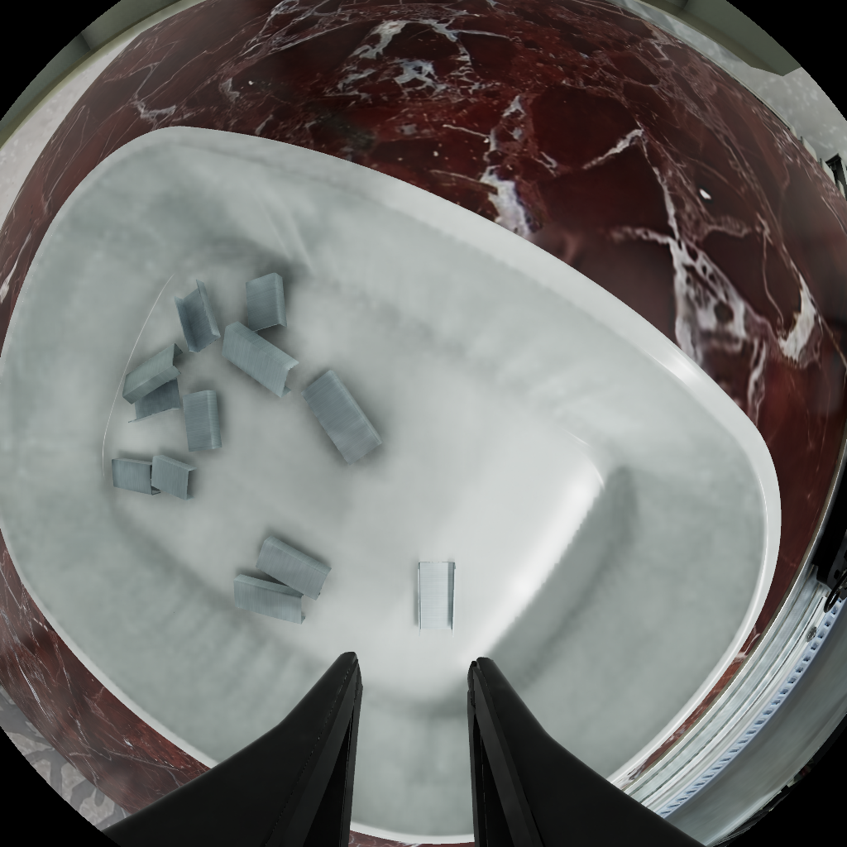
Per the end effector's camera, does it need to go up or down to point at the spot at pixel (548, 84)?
up
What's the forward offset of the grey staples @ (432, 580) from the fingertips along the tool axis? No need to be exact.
5 cm
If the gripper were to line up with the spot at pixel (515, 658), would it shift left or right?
right
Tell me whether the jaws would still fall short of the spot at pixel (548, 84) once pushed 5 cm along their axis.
yes
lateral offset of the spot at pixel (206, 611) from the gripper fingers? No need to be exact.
9 cm to the left
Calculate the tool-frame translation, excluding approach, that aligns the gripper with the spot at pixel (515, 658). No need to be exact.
4 cm to the right, 4 cm down
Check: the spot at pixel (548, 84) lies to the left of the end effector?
no
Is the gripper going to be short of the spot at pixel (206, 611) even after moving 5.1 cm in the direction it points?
no
